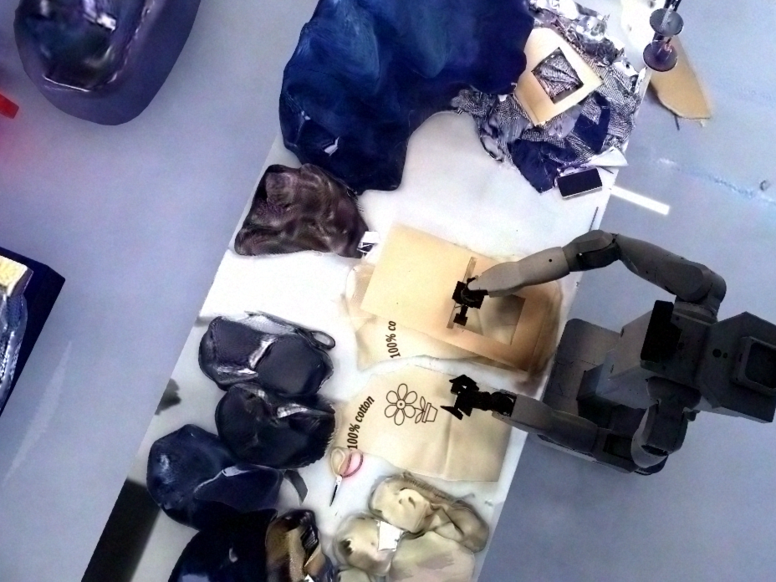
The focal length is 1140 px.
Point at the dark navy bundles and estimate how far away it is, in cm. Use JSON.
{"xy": [303, 369], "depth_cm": 380.7}
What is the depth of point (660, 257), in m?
3.50
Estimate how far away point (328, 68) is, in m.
3.96
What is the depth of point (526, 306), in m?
3.97
